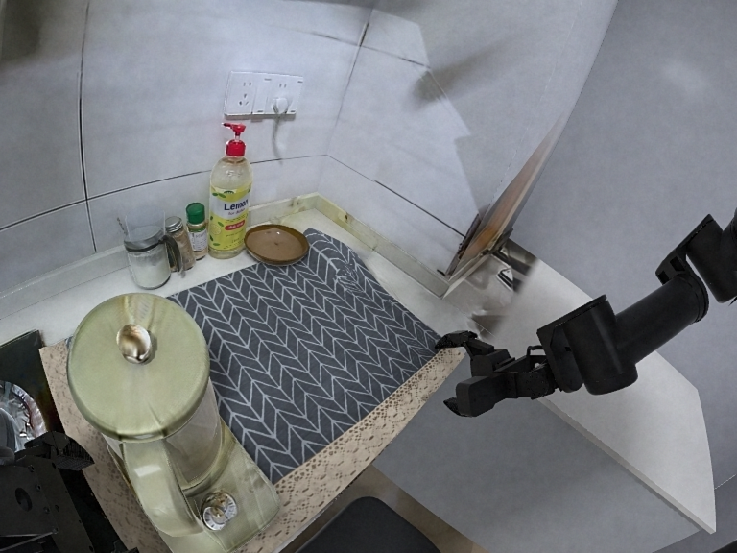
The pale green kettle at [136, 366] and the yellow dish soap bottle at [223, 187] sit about 40.7 centimetres from each other.
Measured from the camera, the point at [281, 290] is 62.1 centimetres away.
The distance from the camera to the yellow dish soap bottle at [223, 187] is 53.7 centimetres.
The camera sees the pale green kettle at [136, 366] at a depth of 20.6 centimetres.
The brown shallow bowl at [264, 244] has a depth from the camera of 71.1 centimetres.
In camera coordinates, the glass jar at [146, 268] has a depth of 48.7 centimetres.
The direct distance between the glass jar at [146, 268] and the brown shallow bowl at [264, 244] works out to 27.7 centimetres.
